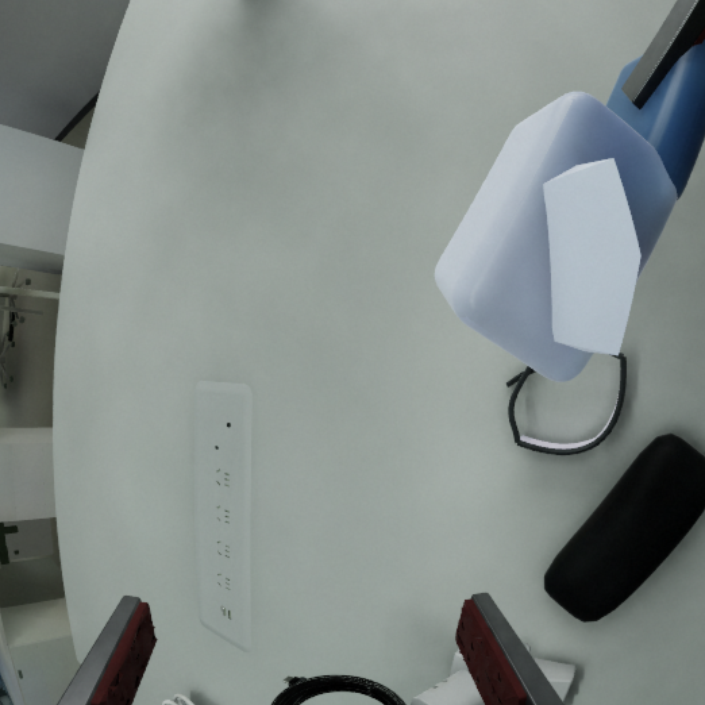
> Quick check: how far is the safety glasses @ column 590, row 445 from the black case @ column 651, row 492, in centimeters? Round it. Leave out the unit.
5
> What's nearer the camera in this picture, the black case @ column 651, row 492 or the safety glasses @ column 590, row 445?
black case
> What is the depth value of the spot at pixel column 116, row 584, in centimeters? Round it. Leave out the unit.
60
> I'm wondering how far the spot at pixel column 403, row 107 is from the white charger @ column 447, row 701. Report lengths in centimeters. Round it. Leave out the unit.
46
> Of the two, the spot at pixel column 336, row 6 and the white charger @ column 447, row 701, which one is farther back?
spot at pixel column 336, row 6
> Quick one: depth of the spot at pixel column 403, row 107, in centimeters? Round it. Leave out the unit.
34
